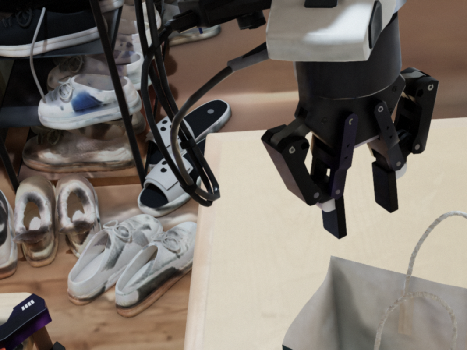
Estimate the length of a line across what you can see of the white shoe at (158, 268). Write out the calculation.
Physical size ≈ 9.9 cm
Endpoints: (141, 249), (172, 284)
Size in the image = √((172 − 141)² + (284 − 249)²) = 47 px
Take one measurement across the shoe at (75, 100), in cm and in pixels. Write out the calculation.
Physical size ≈ 11.2 cm
Endpoints: (70, 75), (82, 127)
Size in the image = √((82 − 70)² + (127 − 75)²) = 53 px
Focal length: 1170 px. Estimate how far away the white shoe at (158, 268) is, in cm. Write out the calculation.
Distance from the camera = focal length × physical size ÷ size in the image = 1170 × 9.9 ÷ 47 = 246.4 cm
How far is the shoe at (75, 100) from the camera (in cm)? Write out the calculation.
Distance from the camera = focal length × physical size ÷ size in the image = 1170 × 11.2 ÷ 53 = 247.2 cm
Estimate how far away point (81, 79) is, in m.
2.459
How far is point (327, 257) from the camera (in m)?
1.393
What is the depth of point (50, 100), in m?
2.442
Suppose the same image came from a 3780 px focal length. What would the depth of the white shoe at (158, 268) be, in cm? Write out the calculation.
Distance from the camera = focal length × physical size ÷ size in the image = 3780 × 9.9 ÷ 47 = 796.2 cm
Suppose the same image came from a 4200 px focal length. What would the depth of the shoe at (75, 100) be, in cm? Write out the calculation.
Distance from the camera = focal length × physical size ÷ size in the image = 4200 × 11.2 ÷ 53 = 887.5 cm
